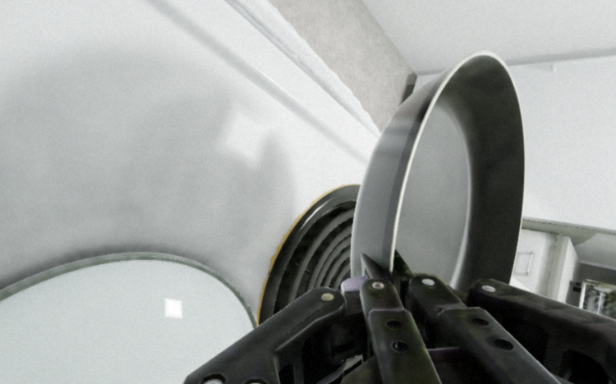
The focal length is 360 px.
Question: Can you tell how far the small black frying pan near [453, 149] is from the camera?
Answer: 25.7 cm

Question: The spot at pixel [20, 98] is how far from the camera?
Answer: 17.3 cm

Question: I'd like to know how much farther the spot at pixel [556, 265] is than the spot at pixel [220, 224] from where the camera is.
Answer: 123.5 cm

